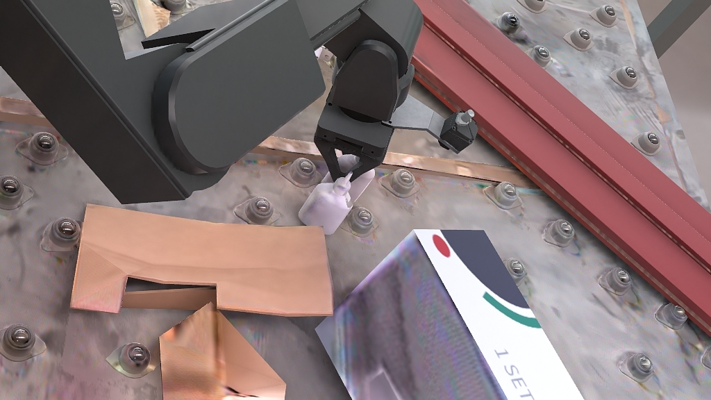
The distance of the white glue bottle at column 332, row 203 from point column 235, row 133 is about 13 inches.
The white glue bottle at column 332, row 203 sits 45 inches from the camera.
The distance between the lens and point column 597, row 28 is 61 inches.
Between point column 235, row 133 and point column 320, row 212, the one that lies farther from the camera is point column 320, row 212.
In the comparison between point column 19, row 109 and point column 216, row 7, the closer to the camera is point column 216, row 7.
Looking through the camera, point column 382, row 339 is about 40 inches away.
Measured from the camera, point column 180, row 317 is 42 inches away.
